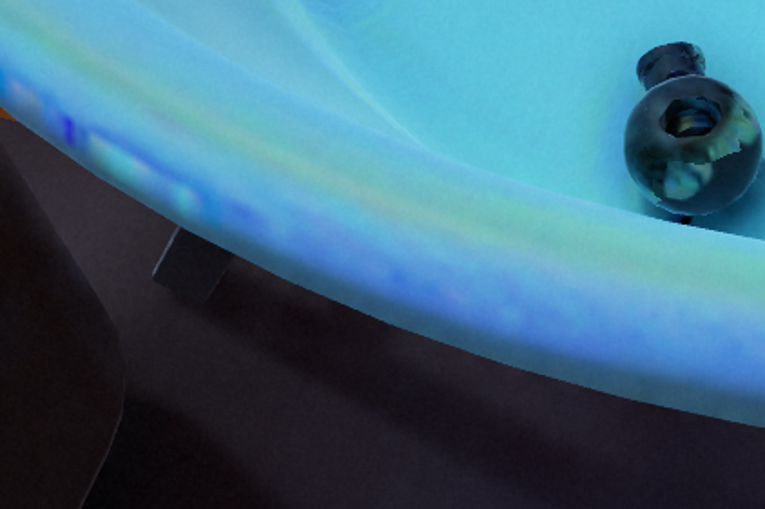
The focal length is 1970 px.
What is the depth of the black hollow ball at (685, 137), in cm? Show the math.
True span ~ 1.8 cm
Opposite edges: (645, 92), (739, 197)
Span in the image = sqrt((739 - 645)**2 + (197 - 92)**2) = 141 px
Distance = focal length * true span / span in the image = 1970 * 1.8 / 141 = 25.1 cm
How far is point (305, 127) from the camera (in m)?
0.16
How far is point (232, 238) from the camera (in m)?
0.16
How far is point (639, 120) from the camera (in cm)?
25.1
